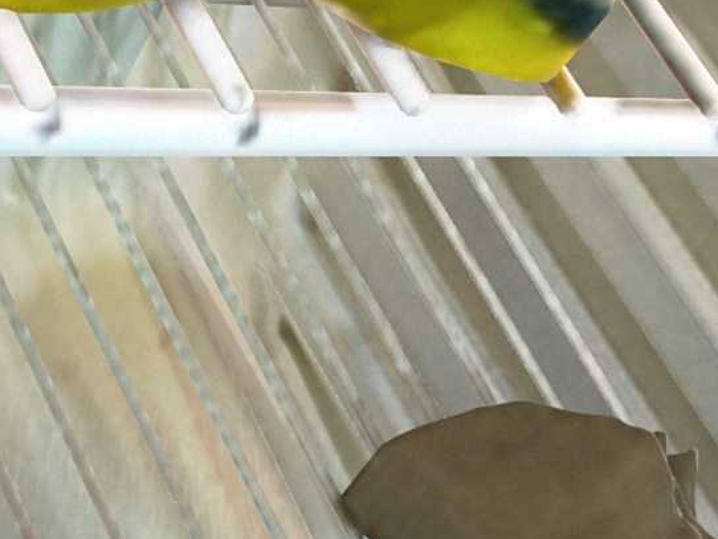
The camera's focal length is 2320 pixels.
Checking: how far is the spot at x=276, y=526 from the spot at x=624, y=278, in m? -> 0.158m
Checking: how far is the spot at x=217, y=98 from the spot at x=241, y=502, in m? -> 0.573m
Checking: how far is the spot at x=7, y=97 from the spot at x=240, y=393, in m? -> 0.612m
What's the front-to-back distance from the spot at x=7, y=97 to the spot at x=276, y=526, relative to the camera, in m? -> 0.349m
Can you tell how far the spot at x=559, y=118 is from the camera, in m? -> 0.247m
What's the camera's distance to the spot at x=240, y=393, in m? -> 0.816m
camera to the spot at x=624, y=278 distance pls
In m, please. -> 0.667m
